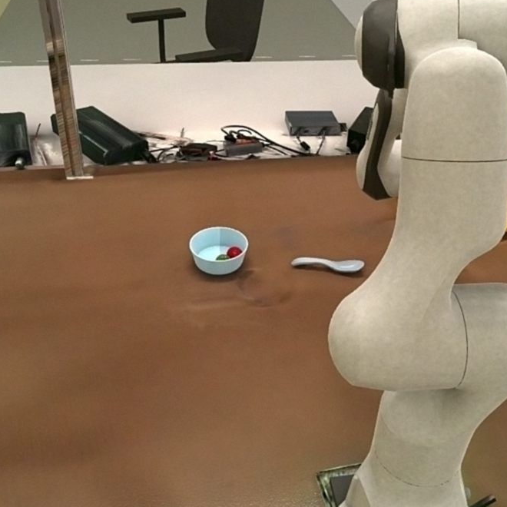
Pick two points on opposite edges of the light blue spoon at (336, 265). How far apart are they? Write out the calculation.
Actual size ≈ 14.8 cm
Opposite edges: (291, 262), (362, 267)
Apparent size = √((362 − 291)² + (267 − 262)²) = 71 px
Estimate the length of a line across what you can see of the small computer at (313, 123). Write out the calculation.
Actual size ≈ 15.5 cm
Opposite edges: (285, 123), (338, 123)
Apparent size = 338 − 285 = 53 px
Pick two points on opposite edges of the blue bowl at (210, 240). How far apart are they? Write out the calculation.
Actual size ≈ 11.3 cm
Opposite edges: (191, 250), (245, 250)
Apparent size = 245 − 191 = 54 px
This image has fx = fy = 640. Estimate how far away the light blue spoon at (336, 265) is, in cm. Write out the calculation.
Depth = focal length × actual size ÷ apparent size = 640 × 14.8 ÷ 71 = 133.4 cm
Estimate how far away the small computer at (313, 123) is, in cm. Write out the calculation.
Depth = focal length × actual size ÷ apparent size = 640 × 15.5 ÷ 53 = 187.2 cm
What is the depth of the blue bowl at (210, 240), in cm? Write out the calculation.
Depth = focal length × actual size ÷ apparent size = 640 × 11.3 ÷ 54 = 133.9 cm
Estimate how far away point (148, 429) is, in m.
0.984
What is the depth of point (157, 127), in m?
1.870
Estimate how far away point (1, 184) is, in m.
1.544
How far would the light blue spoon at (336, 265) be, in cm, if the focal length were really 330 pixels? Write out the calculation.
Depth = focal length × actual size ÷ apparent size = 330 × 14.8 ÷ 71 = 68.8 cm
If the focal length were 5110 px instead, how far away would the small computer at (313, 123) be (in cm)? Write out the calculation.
Depth = focal length × actual size ÷ apparent size = 5110 × 15.5 ÷ 53 = 1494.4 cm
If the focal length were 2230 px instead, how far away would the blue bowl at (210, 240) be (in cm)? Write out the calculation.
Depth = focal length × actual size ÷ apparent size = 2230 × 11.3 ÷ 54 = 466.6 cm
